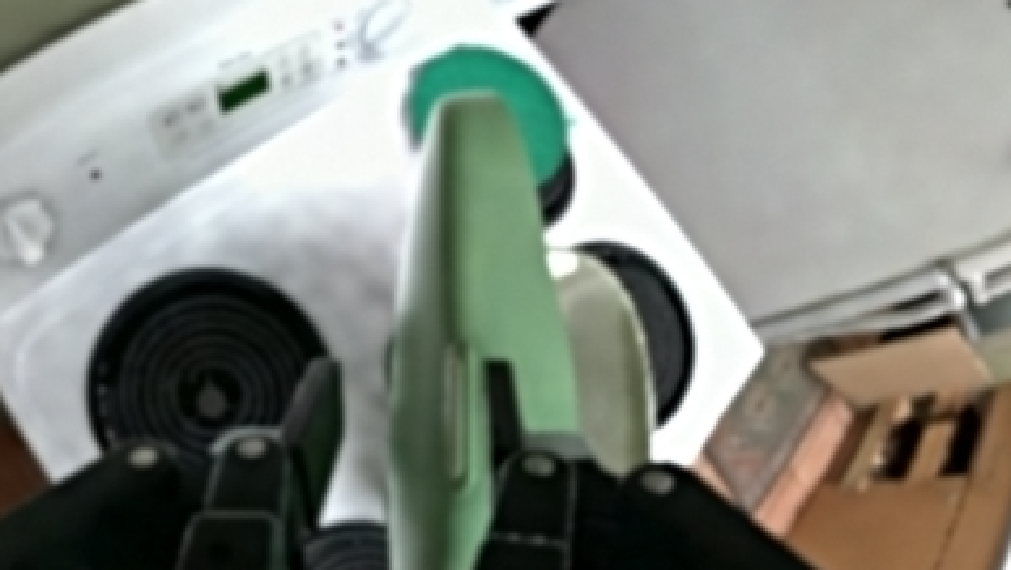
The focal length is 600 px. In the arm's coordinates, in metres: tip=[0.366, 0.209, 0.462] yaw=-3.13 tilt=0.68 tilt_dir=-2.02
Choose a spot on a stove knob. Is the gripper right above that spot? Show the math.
Stove knob: at (16, 226)
Going straight down, the gripper lands at: (297, 421)
Offset right in the image ≈ -0.216 m
Offset up in the image ≈ 0.101 m
Image right, in the arm's axes = (cos(yaw), sin(yaw)) = (cos(-3.13), sin(-3.13)) = (-1.000, -0.012)
Image up, in the arm's axes = (-sin(yaw), cos(yaw)) = (0.012, -1.000)
Move = offset right × image right + offset up × image up = -0.216 × (-1.000, -0.012) + 0.101 × (0.012, -1.000) = (0.217, -0.098) m
Goal = tip + move = (0.366, 0.209) + (0.217, -0.098) = (0.583, 0.111) m
Length of the move = √(0.217² + (-0.098)²) = 0.238 m
Lined up (within 0.02 m)? 0.238 ≥ 0.02, so no
